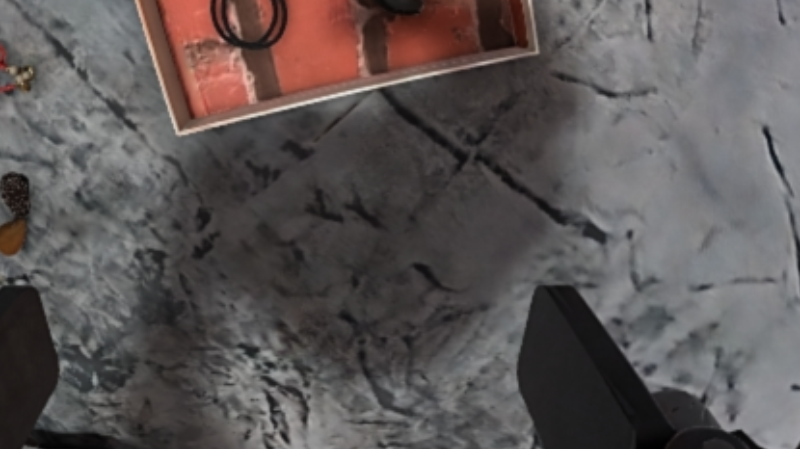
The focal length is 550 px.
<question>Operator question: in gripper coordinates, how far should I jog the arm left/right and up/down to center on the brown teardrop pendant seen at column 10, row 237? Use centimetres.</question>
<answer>left 24.1 centimetres; down 11.7 centimetres</answer>
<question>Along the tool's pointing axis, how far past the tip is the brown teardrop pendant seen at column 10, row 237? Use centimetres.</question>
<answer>26.2 centimetres</answer>
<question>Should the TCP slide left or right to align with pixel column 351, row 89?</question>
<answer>right</answer>
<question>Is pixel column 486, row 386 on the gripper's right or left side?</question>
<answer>right</answer>
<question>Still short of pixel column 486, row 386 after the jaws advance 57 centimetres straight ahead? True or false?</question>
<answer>false</answer>
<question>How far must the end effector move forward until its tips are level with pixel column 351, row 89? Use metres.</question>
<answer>0.243 metres</answer>
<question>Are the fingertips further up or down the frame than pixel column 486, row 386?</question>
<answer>up</answer>
